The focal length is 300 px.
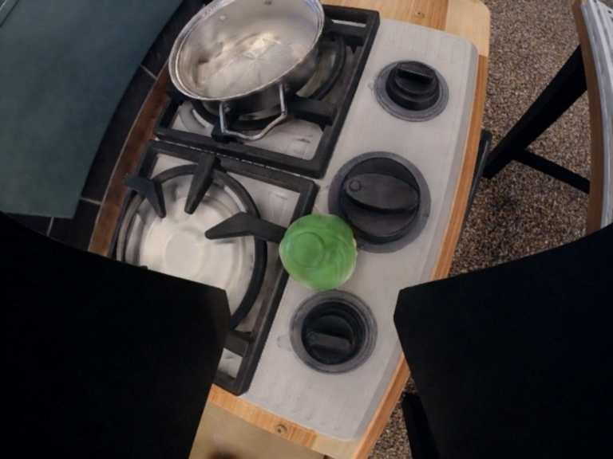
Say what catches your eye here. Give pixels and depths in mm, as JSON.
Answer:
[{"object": "stove knob", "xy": [330, 341], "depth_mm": 139}]

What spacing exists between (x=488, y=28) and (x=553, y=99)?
0.784 feet

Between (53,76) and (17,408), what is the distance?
195mm

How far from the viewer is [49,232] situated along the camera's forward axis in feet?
0.586

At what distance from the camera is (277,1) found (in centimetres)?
16.1

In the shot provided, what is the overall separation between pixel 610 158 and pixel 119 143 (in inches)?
15.93

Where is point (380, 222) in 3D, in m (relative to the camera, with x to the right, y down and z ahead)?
(0.038, -0.004, 0.153)

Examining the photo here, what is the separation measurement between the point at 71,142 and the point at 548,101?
1.806ft

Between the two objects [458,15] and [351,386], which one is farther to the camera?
[458,15]

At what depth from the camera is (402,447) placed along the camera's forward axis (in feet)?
1.962

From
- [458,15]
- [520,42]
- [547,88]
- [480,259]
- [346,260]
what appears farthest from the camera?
[520,42]

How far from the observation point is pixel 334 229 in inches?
5.02

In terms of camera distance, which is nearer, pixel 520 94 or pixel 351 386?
pixel 351 386

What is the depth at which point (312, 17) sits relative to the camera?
0.155 meters

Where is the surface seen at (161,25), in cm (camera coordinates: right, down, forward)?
(-11.5, -16.2, 18.2)

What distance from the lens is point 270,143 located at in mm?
186

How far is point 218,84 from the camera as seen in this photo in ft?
0.579

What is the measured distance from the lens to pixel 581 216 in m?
0.578
